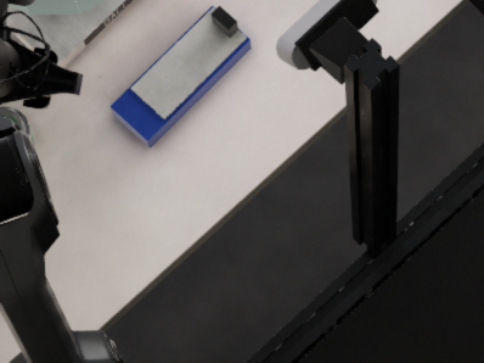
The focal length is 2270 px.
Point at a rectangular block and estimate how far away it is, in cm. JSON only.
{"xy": [184, 73], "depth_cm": 219.0}
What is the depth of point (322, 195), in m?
2.960
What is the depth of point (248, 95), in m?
2.211
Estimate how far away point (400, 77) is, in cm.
300.7
